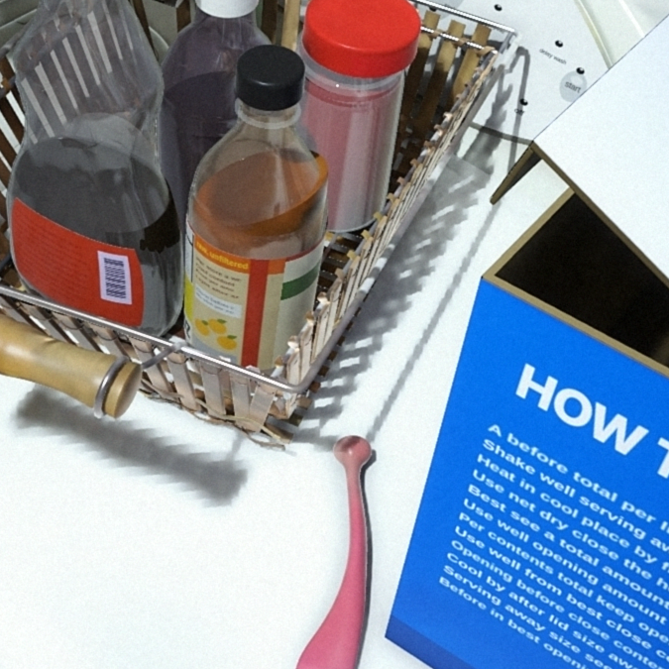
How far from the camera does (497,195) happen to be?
345 millimetres

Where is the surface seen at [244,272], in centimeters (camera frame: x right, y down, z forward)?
(-4.2, -2.9, 56.1)

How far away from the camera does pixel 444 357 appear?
26.37 inches

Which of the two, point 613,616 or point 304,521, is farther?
point 304,521

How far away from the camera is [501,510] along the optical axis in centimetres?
44.5

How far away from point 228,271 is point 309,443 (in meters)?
0.109

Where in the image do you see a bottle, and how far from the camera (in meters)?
(95, 133), 0.545 meters

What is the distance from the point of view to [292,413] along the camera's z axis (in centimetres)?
62.9

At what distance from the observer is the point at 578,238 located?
1.486 feet

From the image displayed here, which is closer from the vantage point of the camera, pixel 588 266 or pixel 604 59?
pixel 588 266

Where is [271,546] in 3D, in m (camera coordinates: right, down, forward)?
(-0.030, 0.101, 0.578)

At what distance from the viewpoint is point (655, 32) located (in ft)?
1.207

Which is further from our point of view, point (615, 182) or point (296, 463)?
point (296, 463)

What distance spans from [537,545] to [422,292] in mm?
276

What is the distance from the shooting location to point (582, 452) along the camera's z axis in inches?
15.79

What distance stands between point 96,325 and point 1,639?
144 millimetres

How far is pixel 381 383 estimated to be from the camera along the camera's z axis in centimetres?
65.2

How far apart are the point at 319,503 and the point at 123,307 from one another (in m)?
0.141
